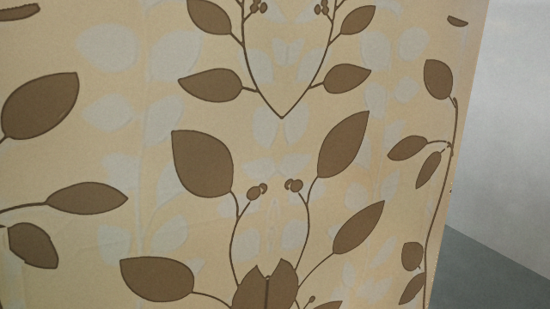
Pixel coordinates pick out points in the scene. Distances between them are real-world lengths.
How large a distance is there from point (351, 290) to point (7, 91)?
795 mm

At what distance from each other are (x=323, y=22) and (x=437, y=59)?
30.7 cm

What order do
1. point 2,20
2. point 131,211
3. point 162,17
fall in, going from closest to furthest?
1. point 2,20
2. point 162,17
3. point 131,211

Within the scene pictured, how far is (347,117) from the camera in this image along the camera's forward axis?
96.0cm

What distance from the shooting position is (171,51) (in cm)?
74.0

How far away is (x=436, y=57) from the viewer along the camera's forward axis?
1.038 meters

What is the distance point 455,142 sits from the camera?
1158 mm

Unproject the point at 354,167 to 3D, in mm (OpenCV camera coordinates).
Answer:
(157, 26, 1012)

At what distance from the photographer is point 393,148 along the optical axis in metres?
1.054

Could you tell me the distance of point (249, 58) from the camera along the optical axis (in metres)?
0.811

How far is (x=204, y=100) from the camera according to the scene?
793 mm

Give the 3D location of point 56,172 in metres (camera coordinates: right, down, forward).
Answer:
(-0.303, 0.026, 0.708)

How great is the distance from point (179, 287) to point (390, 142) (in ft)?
1.648

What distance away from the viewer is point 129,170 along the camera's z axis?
76.4 cm

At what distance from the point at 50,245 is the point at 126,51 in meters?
0.300

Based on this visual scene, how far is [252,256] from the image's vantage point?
0.944m

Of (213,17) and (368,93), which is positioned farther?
(368,93)

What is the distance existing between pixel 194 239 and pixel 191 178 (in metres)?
0.113

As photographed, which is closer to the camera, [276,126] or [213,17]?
[213,17]

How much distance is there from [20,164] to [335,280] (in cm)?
67.2

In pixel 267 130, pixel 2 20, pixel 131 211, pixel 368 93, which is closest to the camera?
pixel 2 20

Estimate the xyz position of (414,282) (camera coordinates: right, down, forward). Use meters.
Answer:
(0.340, 0.313, 1.245)

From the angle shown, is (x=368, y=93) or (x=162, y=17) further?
(x=368, y=93)
